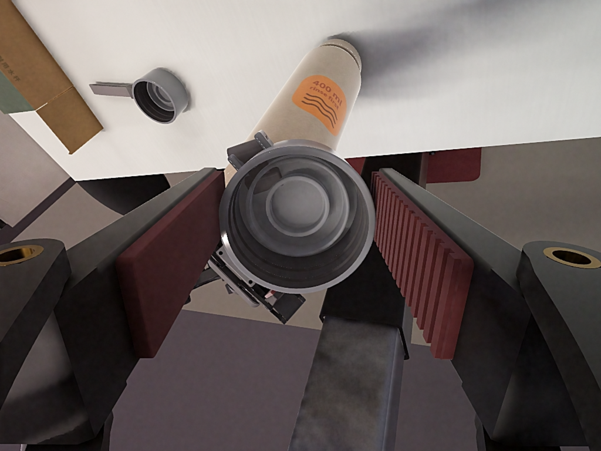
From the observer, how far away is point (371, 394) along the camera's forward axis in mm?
512

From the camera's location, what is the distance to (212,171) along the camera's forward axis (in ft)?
0.374

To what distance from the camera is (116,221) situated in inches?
2.65

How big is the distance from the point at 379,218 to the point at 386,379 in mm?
500

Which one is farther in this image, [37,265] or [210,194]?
[210,194]

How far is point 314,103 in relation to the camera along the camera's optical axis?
0.695 ft

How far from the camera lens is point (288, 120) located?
196 millimetres

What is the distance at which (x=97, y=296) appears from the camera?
49 millimetres

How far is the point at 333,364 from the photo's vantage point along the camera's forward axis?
564 millimetres

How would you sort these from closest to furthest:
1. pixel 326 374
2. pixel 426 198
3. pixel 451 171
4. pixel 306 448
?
pixel 426 198
pixel 306 448
pixel 326 374
pixel 451 171

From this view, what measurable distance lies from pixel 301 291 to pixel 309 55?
0.703 feet

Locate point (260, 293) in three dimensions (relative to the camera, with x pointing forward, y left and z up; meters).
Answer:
(0.352, 0.043, -0.073)

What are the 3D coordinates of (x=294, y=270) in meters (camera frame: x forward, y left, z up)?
(0.133, 0.002, -0.018)

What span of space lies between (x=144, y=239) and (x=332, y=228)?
0.089 m

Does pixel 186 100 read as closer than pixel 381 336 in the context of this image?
Yes

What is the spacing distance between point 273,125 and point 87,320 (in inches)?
6.46

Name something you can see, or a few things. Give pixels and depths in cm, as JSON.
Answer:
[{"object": "grey lid", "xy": [280, 242], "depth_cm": 14.2}]

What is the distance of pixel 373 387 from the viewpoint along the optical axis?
518mm
